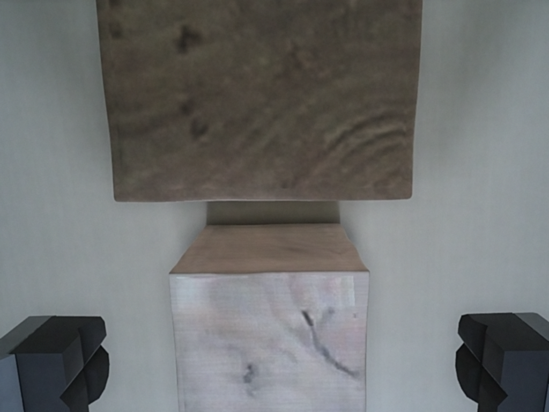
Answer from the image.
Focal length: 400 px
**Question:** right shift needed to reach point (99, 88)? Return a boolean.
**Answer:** False

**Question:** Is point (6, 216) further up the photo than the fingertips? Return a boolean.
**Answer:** True

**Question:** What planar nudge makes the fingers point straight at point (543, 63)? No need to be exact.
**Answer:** Right: 3 inches; up: 2 inches

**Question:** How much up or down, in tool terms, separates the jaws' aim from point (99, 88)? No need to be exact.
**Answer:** Up: 2 inches

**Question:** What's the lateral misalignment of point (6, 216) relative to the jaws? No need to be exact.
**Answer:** Left: 3 inches

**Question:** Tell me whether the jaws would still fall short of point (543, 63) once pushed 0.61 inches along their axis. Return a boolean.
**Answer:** True

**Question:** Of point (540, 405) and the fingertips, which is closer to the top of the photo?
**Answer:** The fingertips

